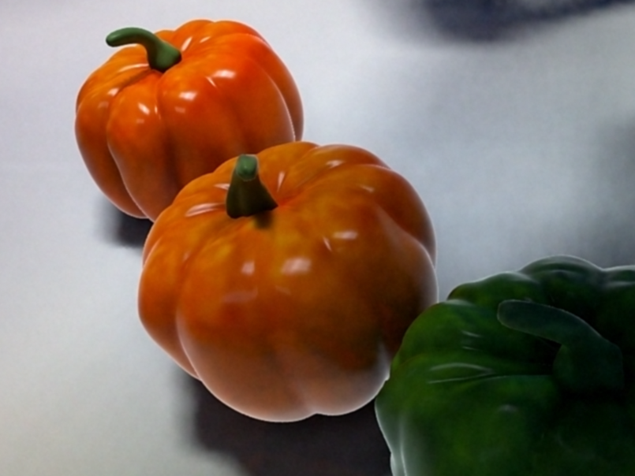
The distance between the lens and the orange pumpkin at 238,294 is sixteen centimetres.
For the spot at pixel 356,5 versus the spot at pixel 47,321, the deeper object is the spot at pixel 356,5.
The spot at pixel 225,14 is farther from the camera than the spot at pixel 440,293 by seventeen centimetres.
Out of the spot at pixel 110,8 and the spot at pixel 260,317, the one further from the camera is the spot at pixel 110,8.
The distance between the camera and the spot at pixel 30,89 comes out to thirty-nine centimetres.
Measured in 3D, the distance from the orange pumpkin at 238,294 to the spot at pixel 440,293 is nine centimetres.
